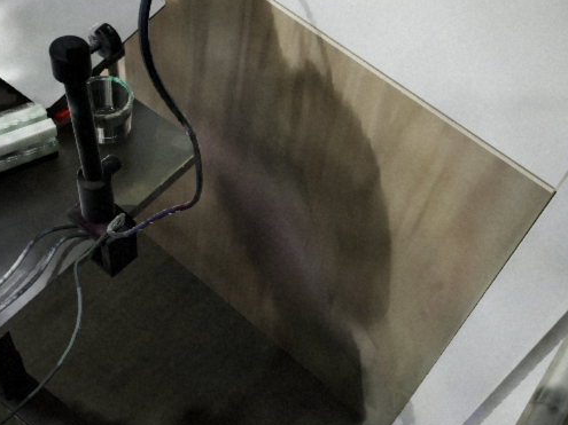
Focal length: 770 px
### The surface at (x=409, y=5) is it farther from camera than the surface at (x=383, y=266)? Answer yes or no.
No

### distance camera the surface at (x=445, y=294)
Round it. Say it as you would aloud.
One hundred eighteen centimetres

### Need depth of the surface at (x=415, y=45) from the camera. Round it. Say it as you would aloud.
Ninety-two centimetres

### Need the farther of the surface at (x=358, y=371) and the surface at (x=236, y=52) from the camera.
The surface at (x=358, y=371)

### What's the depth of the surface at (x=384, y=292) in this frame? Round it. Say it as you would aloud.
One hundred twenty-nine centimetres

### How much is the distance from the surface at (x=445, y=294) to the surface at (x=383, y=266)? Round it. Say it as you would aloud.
Twelve centimetres

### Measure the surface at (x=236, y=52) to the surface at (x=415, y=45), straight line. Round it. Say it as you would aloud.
Thirty-four centimetres

